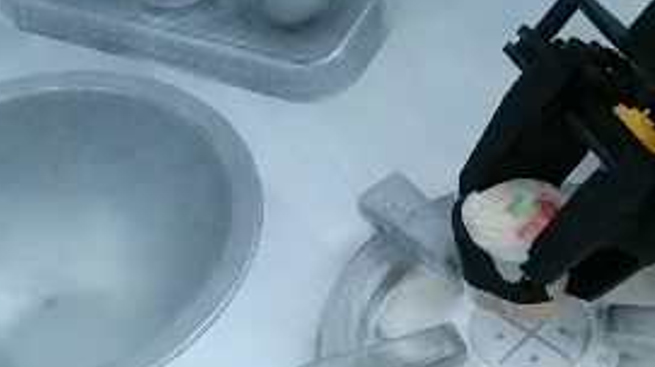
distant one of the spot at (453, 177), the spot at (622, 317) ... the spot at (453, 177)
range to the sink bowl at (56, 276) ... 57.4 cm
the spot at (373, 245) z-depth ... 48.0 cm
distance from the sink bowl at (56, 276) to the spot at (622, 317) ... 23.7 cm
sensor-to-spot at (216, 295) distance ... 48.3 cm
